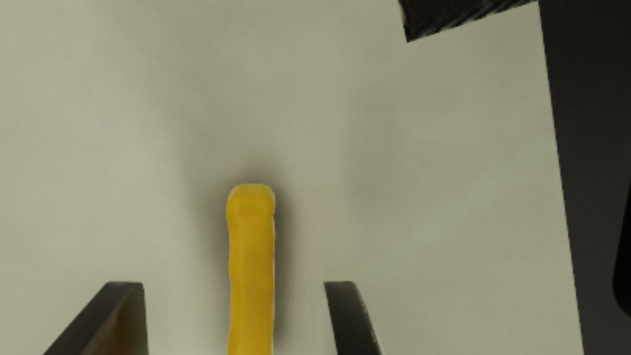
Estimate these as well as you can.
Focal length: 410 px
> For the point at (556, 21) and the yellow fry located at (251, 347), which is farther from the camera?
point at (556, 21)
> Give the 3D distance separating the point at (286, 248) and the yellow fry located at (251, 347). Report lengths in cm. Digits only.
2.8
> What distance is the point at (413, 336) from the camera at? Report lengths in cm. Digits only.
12.7
